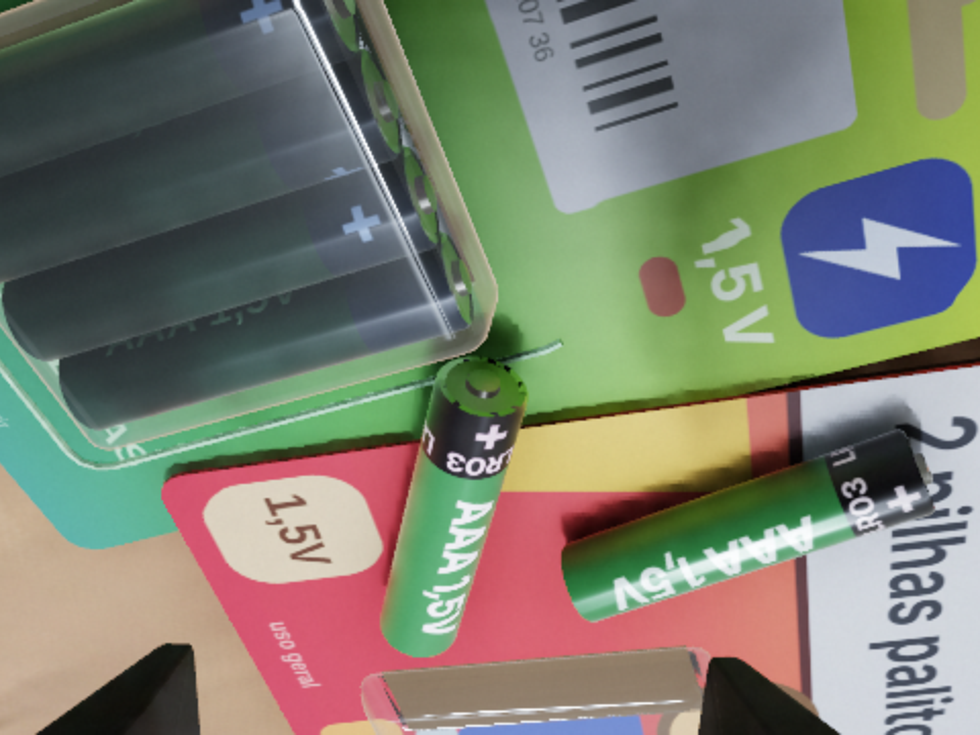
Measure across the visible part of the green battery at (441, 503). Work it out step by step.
Physical span ≈ 1.0 cm
Edge pixels: (408, 494), (492, 519)
Apparent span = sqrt((492 - 408)^2 + (519 - 494)^2) = 88 px
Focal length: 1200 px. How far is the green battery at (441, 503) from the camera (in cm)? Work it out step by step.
Distance from the camera = focal length * physical span / apparent span = 1200 * 1.0 / 88 = 13.6 cm
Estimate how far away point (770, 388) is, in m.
0.141
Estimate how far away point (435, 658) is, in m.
0.170
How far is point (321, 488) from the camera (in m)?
0.146
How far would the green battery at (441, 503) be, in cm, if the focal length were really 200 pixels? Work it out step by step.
Distance from the camera = focal length * physical span / apparent span = 200 * 1.0 / 88 = 2.3 cm
